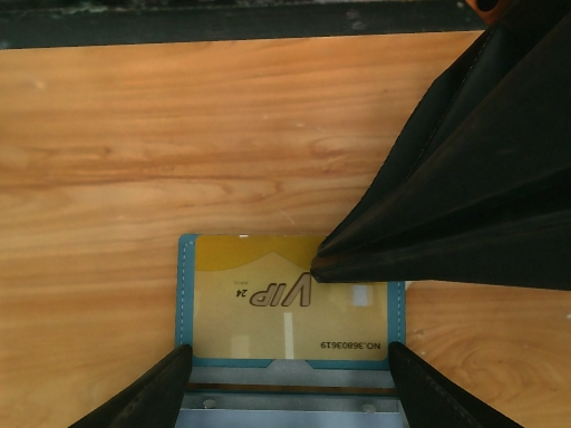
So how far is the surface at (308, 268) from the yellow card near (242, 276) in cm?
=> 3.0 centimeters
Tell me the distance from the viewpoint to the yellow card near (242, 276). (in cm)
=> 8.6 centimeters
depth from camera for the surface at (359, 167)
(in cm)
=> 9.3 centimeters
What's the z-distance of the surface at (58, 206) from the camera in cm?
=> 9.3 centimeters
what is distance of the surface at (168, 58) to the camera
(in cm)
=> 9.5 centimeters
